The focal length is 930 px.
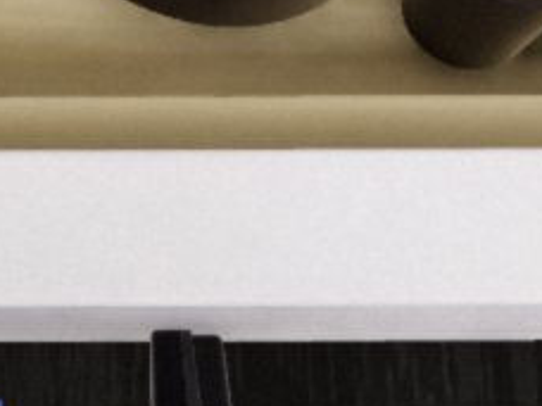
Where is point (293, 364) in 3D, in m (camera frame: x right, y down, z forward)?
(0.020, 0.158, 0.940)

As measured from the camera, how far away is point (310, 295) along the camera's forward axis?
108 millimetres

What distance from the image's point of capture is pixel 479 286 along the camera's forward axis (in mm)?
111

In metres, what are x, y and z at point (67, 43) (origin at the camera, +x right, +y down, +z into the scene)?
(-0.050, -0.039, 0.221)

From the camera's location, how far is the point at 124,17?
22.4 cm

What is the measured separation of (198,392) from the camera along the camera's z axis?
5.68 inches

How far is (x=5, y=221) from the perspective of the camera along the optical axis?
105mm

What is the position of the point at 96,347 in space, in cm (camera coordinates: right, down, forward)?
(-17.3, 14.4, 91.5)

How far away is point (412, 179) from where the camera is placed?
0.112m

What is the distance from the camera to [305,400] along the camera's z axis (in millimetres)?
936

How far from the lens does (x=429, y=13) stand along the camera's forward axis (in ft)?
0.716

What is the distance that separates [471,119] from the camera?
5.57 inches
